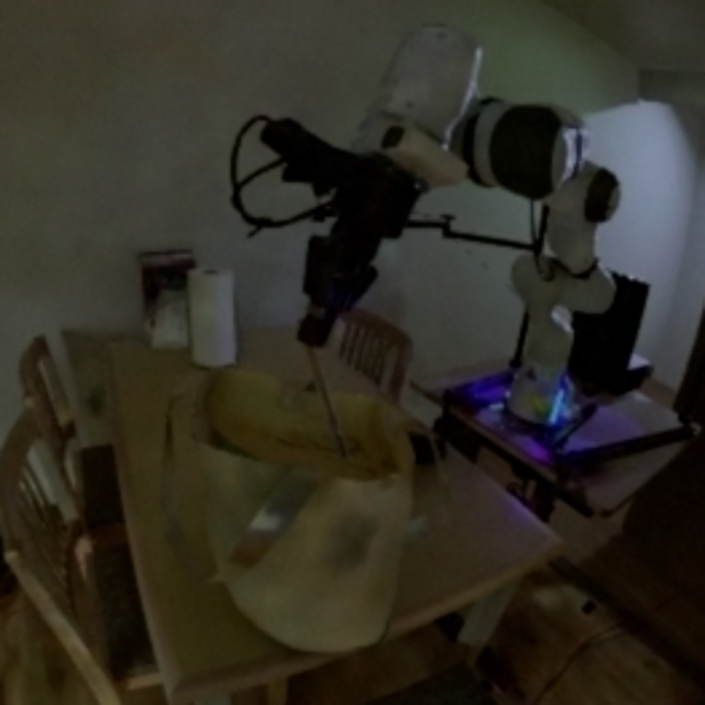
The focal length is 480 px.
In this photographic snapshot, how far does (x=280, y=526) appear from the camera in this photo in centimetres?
39.6

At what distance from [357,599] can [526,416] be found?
758mm

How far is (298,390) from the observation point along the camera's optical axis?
0.620 m

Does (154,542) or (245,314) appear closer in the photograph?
(154,542)

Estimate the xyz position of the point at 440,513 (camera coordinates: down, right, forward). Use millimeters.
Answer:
(206, 118, 591)

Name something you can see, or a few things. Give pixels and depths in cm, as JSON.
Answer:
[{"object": "box", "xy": [159, 280], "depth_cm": 147.1}, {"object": "paper towel roll", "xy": [207, 339], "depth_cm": 135.9}]

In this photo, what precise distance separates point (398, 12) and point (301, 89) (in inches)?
22.82

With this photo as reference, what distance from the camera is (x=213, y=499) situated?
536 mm

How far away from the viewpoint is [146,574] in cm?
64.6

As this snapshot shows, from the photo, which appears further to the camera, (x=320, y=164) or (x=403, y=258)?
(x=403, y=258)

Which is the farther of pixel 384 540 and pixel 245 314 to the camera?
pixel 245 314

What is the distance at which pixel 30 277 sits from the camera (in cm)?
129.2

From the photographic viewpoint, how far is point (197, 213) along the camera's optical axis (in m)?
1.530

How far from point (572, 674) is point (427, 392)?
1122 millimetres

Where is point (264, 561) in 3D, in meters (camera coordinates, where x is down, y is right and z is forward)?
(0.229, -0.093, 0.482)

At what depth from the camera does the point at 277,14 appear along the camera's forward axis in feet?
4.581

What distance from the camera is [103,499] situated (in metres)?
1.218

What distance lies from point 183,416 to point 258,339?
599mm
